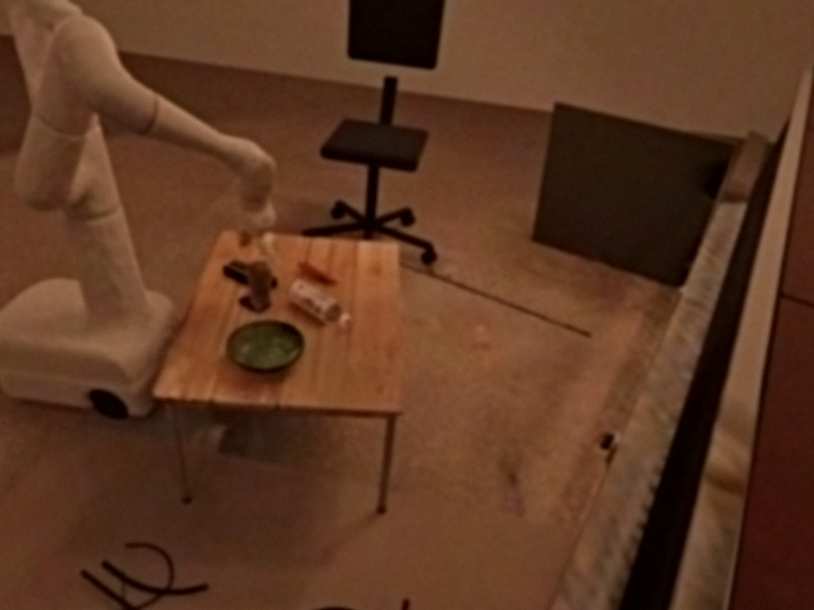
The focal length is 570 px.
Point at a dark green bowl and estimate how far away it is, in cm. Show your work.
Location: (284, 344)
Edge pixels: (225, 348), (303, 348)
Span in pixels = 303 - 225 = 78 px
True span: about 19.0 cm
Depth = focal length * true span / span in pixels = 570 * 19.0 / 78 = 138.8 cm
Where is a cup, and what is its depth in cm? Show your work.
Location: (256, 269)
Edge pixels: (257, 261), (265, 306)
Span in pixels = sqrt((265 - 257)^2 + (306 - 261)^2) = 46 px
True span: about 12.7 cm
Depth = focal length * true span / span in pixels = 570 * 12.7 / 46 = 157.4 cm
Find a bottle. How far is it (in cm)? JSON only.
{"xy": [327, 305], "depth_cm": 156.6}
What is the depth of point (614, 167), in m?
2.601
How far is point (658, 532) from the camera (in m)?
1.297
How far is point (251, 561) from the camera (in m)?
1.525
